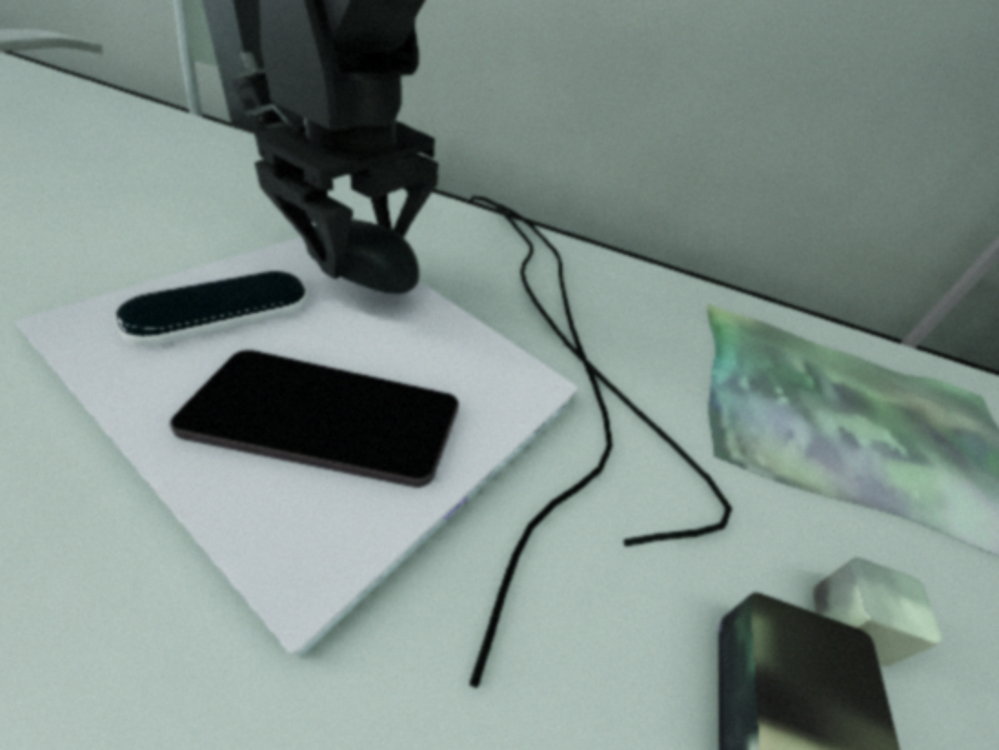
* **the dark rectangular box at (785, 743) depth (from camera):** 20.6 cm
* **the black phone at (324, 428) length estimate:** 15.8 cm
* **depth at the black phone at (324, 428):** 29.4 cm
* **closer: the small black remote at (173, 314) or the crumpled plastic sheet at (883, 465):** the small black remote
